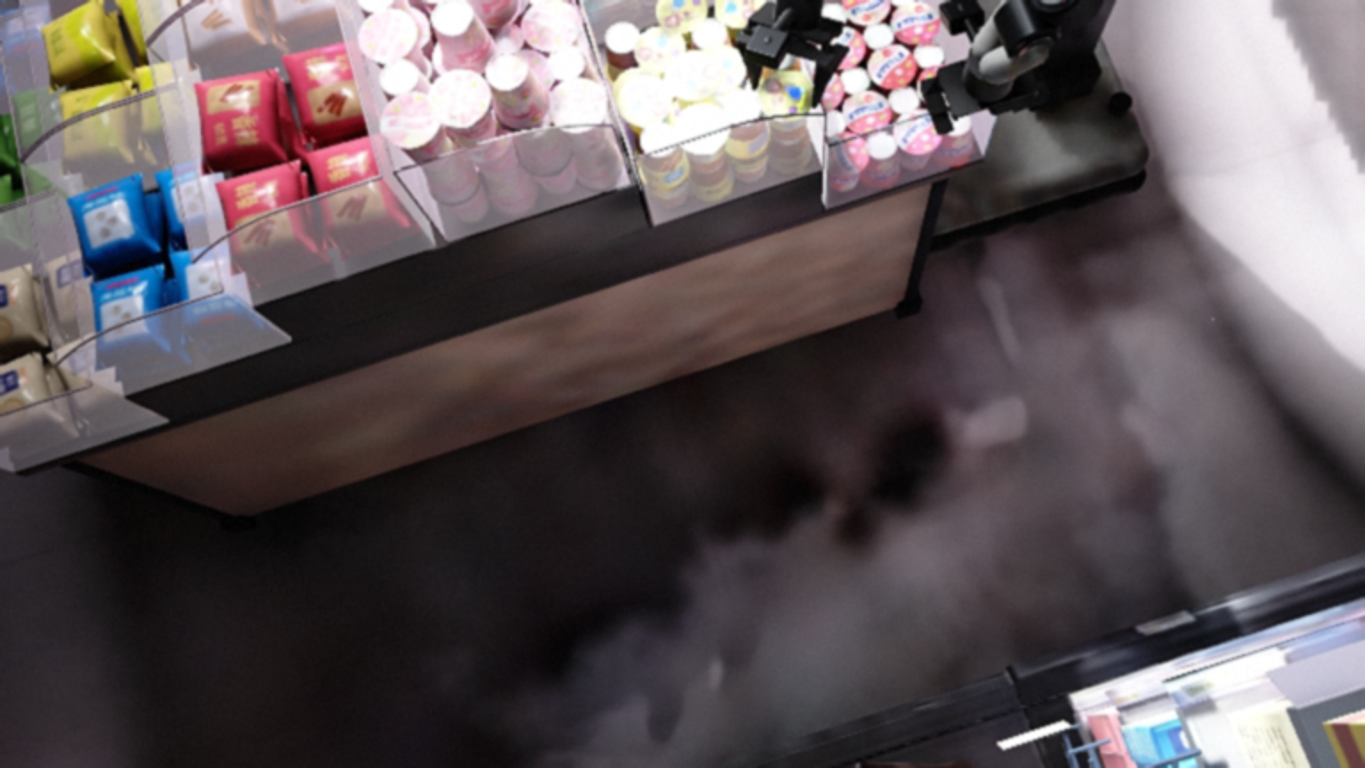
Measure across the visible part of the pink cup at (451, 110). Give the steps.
True size ~ 6.5 cm
Edge pixels: (431, 116), (490, 99)
Apparent size = sqrt((490 - 431)**2 + (116 - 99)**2) = 61 px
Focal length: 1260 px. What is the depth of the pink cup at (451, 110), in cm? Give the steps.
Depth = focal length * true size / apparent size = 1260 * 6.5 / 61 = 134.3 cm
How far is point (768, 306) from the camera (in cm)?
223.7
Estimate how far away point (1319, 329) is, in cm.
243.6
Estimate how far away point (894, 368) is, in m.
2.49
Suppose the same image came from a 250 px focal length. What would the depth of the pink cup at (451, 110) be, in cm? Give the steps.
Depth = focal length * true size / apparent size = 250 * 6.5 / 61 = 26.6 cm
